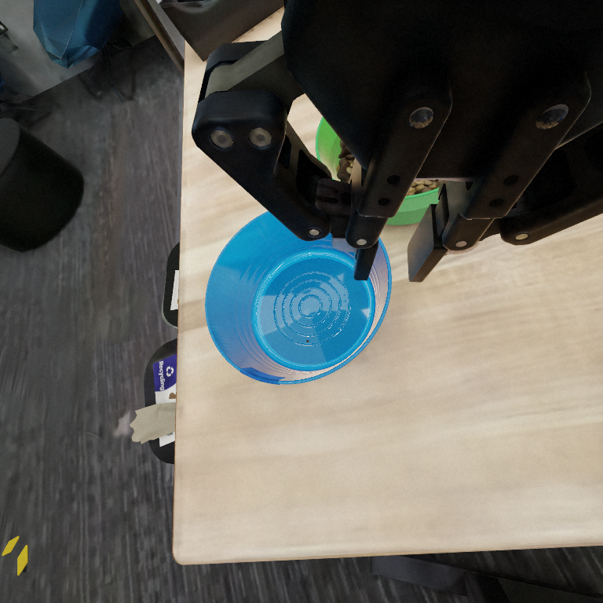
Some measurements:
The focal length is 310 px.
### I'd like to know the distance between the surface at (x=309, y=184) and the surface at (x=379, y=563). In cm, please. Return JSON.
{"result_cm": 113.0}

### Depth of the surface at (x=309, y=184) from the viewer in cm? Return JSON.
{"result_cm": 11.8}

### Between the surface at (x=358, y=188) and the beige paper at pixel (x=163, y=414), which is at greater depth? Return JSON.
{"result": "beige paper at pixel (x=163, y=414)"}

### I'd like the distance from the camera to the surface at (x=139, y=544). In cm, please. Return JSON.
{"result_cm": 119.5}

### Of the two, the surface at (x=379, y=563) and the surface at (x=257, y=34), which is closest to the camera? Return JSON.
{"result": "surface at (x=257, y=34)"}

